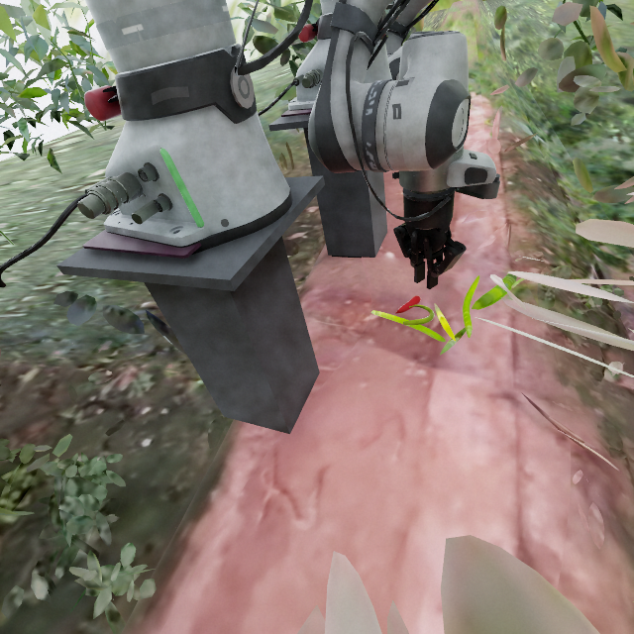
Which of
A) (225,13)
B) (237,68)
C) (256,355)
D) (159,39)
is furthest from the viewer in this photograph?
(256,355)

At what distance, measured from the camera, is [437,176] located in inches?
19.82

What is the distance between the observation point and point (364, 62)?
452 mm

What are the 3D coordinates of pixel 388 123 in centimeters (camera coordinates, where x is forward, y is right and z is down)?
(39.9, 7.8, -21.0)

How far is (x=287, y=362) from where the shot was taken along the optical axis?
1.806 feet

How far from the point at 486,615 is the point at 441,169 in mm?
503

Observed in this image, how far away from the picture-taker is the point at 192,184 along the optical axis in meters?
0.34

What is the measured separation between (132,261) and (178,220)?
0.212 ft

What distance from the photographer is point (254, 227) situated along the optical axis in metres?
0.38

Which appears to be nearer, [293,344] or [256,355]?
[256,355]

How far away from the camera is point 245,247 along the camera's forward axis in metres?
0.36

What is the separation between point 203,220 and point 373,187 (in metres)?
0.59

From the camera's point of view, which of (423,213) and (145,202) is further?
(423,213)

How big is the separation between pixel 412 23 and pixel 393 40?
54mm

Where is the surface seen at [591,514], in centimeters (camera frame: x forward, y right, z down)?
(42.9, 32.0, 23.0)

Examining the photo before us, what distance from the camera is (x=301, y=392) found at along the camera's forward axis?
23.95 inches

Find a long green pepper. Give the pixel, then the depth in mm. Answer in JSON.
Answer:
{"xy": [498, 293], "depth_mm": 716}

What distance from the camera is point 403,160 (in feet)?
1.38
